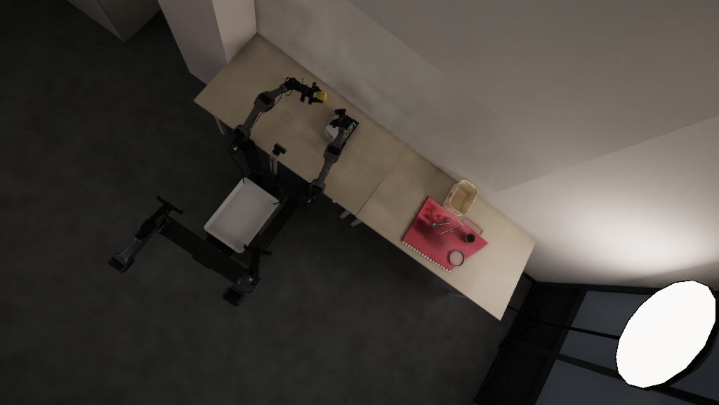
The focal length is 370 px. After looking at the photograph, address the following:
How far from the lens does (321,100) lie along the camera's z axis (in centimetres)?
253.9

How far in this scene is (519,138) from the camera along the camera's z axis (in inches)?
80.69

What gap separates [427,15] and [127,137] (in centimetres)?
268.7

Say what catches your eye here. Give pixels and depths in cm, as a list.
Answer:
- red cloth (432,243): 272.8 cm
- cream tub (466,193): 287.0 cm

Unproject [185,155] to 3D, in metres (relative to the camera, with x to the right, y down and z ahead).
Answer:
(-1.492, -0.407, 3.204)

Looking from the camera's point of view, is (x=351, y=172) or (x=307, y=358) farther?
(x=307, y=358)

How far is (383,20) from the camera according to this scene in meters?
1.888

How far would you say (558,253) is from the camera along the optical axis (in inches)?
114.80

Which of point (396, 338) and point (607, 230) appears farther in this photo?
point (396, 338)

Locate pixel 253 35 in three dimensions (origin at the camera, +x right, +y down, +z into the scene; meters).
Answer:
(-0.775, -1.214, 2.719)

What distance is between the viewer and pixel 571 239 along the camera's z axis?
8.622 feet

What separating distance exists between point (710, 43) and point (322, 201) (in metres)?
2.688

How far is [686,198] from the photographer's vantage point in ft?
5.673

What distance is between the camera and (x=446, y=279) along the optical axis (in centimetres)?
272.1

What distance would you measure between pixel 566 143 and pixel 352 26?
1.289 metres

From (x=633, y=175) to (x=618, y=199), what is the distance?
0.241m

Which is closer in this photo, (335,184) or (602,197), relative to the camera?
(602,197)

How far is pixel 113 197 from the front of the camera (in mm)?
3029
